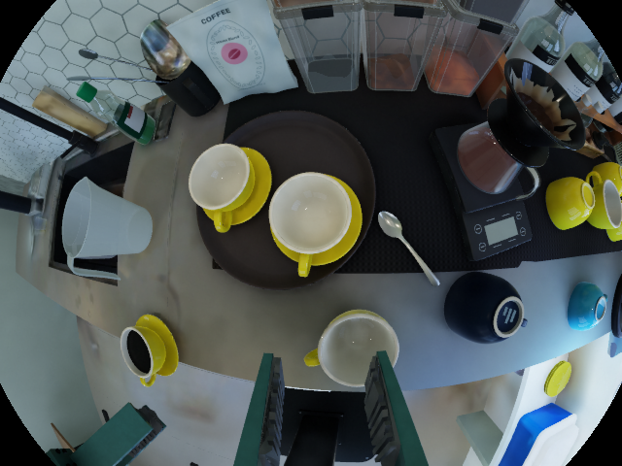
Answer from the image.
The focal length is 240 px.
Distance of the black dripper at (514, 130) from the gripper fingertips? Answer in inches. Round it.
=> 11
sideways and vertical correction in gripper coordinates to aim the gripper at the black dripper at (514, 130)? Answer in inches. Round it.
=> 8 to the right, 5 up
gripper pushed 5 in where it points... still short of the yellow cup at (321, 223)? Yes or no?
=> Yes
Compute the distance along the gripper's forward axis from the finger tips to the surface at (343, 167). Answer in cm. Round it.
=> 28
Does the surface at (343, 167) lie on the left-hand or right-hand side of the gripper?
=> right
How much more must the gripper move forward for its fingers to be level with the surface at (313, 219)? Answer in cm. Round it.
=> 24
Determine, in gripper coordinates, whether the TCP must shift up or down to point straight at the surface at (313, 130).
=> up
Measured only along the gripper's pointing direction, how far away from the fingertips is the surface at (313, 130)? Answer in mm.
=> 321
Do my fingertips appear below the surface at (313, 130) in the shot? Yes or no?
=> Yes
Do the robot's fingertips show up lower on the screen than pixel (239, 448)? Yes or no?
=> No
